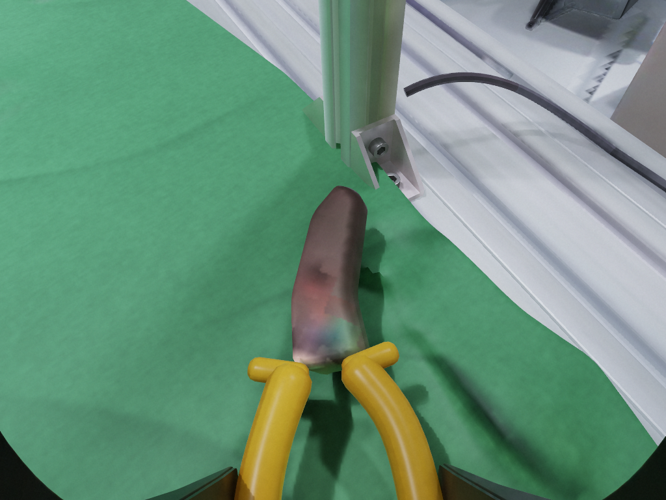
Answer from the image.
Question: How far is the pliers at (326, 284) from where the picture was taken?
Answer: Somewhere near 7 inches.

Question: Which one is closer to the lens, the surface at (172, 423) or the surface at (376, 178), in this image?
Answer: Should be the surface at (172, 423).

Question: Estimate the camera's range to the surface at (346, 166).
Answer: Approximately 11 inches.

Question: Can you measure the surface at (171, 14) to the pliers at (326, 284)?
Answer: Estimated: 12 inches.

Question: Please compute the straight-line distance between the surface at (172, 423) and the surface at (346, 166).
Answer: It comes to 6 inches.

